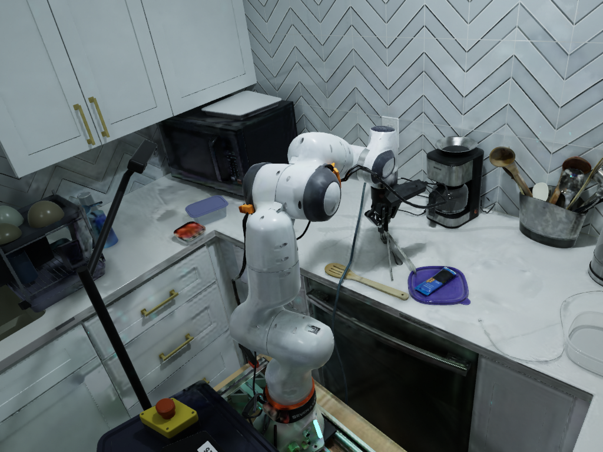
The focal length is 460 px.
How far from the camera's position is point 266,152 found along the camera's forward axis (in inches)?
78.09

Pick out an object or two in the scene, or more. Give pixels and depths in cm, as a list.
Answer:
- container (220, 213): 187.5 cm
- drawer (183, 325): 188.5 cm
- flat tray (251, 106): 194.6 cm

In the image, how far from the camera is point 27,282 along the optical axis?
1606mm

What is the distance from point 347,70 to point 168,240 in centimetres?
96.9

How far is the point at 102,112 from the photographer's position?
1698 mm

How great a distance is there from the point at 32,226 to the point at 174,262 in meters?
0.487

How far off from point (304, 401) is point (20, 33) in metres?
1.390

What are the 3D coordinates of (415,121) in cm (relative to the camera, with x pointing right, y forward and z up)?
(42.6, 173.8, 39.1)

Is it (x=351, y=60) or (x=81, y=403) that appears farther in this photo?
(x=351, y=60)

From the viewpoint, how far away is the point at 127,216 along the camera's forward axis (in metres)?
2.028

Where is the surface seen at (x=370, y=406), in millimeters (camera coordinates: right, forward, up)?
(259, 1737, -677)

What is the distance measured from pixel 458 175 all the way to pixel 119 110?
125.2cm

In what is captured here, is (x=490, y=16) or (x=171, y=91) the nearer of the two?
(x=490, y=16)

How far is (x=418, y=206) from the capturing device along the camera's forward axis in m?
1.217

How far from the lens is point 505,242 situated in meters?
1.533

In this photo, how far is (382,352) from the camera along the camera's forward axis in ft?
4.998

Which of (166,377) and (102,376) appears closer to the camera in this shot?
(102,376)

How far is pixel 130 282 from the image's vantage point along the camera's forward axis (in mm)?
1618
